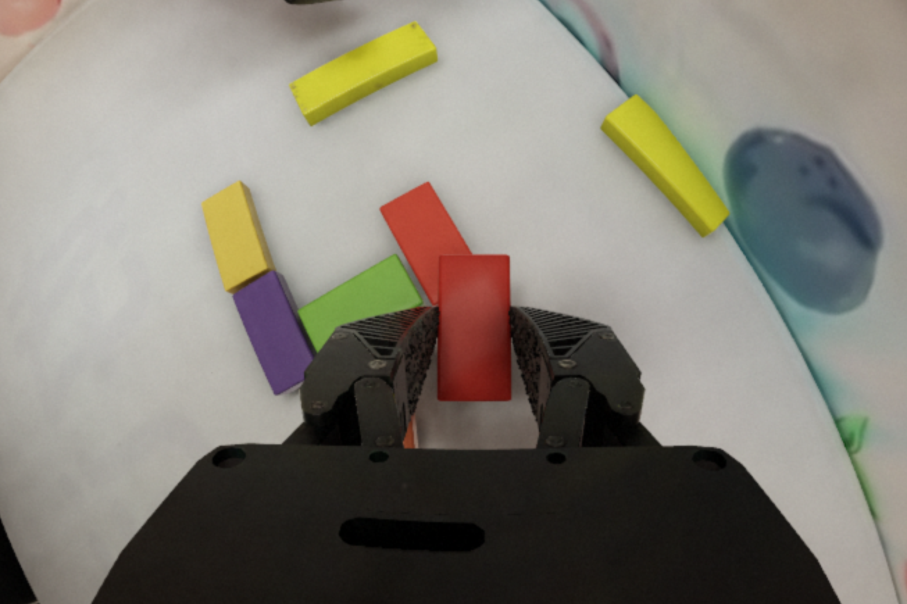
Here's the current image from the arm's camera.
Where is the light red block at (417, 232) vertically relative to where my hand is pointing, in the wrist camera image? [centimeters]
Estimate: 3.0cm up.
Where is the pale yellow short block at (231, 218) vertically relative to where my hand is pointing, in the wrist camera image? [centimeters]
Estimate: 4.0cm up.
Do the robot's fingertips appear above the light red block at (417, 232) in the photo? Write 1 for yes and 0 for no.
0.
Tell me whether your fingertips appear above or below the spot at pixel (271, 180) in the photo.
The fingertips appear below the spot at pixel (271, 180) in the photo.
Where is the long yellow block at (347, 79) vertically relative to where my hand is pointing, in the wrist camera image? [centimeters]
Estimate: 11.9cm up.
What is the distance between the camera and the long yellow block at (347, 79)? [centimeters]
25.3cm or so.
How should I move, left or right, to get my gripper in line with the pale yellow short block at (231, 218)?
Easy: left.
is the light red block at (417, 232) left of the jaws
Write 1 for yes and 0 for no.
1
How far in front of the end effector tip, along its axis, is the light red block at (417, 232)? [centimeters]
4.9cm or so.
